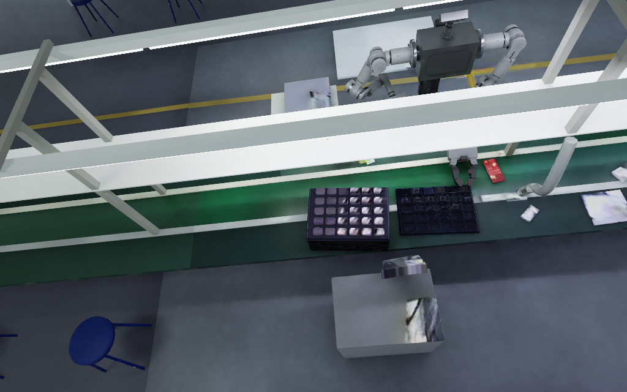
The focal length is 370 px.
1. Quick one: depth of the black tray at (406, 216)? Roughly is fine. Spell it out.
two hundred thirty-five centimetres
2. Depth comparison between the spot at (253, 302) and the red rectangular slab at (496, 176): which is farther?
the spot at (253, 302)
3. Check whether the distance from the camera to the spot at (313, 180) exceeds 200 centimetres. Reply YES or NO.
YES
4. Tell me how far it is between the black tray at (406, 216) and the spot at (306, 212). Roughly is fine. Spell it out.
sixty-five centimetres
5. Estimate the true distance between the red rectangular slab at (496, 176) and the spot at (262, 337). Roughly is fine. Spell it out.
two hundred three centimetres
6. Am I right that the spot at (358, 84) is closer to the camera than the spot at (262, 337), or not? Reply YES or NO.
YES
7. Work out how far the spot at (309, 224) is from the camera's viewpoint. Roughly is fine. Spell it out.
two hundred twenty-two centimetres
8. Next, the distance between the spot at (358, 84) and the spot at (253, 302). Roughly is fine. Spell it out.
one hundred eighty-five centimetres
